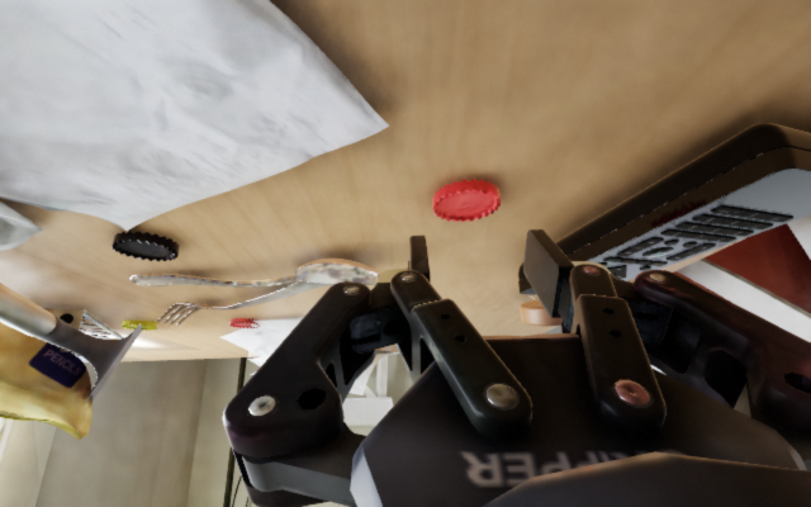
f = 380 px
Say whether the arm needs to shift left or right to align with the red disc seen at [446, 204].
left
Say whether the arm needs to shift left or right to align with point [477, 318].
right
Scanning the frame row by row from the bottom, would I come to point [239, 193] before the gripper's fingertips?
no
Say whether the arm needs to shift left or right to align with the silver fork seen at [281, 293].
left
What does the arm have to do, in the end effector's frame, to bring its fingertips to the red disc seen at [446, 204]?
left by 1.1 cm, up by 1.5 cm, forward by 2.0 cm
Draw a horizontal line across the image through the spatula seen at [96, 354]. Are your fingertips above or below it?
above
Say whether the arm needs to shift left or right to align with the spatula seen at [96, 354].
left
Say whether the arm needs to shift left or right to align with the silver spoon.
left
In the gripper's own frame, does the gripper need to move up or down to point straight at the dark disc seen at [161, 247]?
down
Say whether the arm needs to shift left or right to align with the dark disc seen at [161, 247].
left
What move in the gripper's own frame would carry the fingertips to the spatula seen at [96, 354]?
left by 29.9 cm, down by 15.0 cm, forward by 10.6 cm
